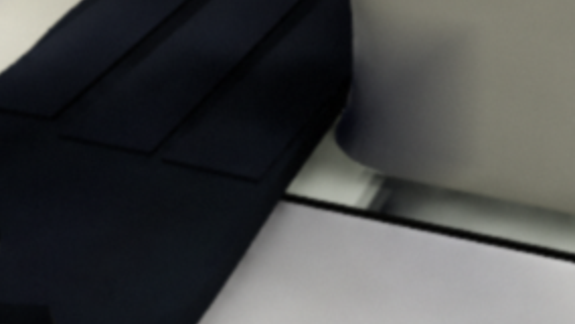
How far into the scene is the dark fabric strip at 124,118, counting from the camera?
7.0in.

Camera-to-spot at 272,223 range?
6.4in.

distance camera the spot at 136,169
6.6in.

